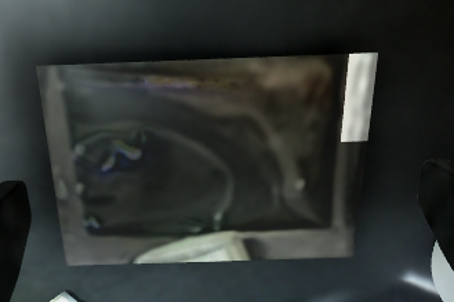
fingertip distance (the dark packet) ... 2 cm
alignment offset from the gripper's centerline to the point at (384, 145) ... right: 5 cm, then up: 0 cm
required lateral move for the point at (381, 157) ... right
